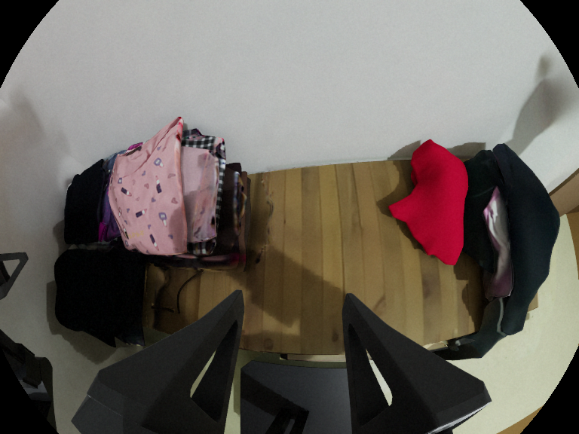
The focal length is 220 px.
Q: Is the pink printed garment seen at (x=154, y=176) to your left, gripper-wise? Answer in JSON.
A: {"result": true}
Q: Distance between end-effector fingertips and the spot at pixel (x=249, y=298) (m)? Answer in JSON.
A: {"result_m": 0.439}
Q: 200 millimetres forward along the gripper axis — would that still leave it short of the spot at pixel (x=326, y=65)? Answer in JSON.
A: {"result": true}
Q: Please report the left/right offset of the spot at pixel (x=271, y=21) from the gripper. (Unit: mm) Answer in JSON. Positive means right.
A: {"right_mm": -39}
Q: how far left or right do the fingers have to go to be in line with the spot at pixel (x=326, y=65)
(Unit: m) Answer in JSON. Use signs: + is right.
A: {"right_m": 0.055}
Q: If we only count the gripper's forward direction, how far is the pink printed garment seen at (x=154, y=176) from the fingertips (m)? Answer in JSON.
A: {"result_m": 0.277}
